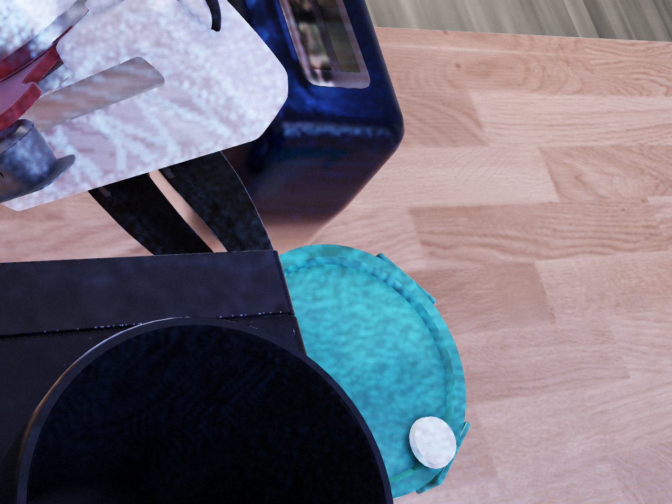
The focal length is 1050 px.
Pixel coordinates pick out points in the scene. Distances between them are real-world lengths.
How far is it from point (510,227) over to point (116,9)?
44.7 centimeters
I'd like to know how much farther point (657,493) is than point (26,49) from where the camera is.
30.7 centimeters
Depth to point (166,236), please.
54.3 centimeters
Tell me if point (116,9) is farther away than point (510,227).
Nope
Let me know the depth of point (549,485).
71.5 centimeters
Find the depth of point (447,199).
79.1 centimeters
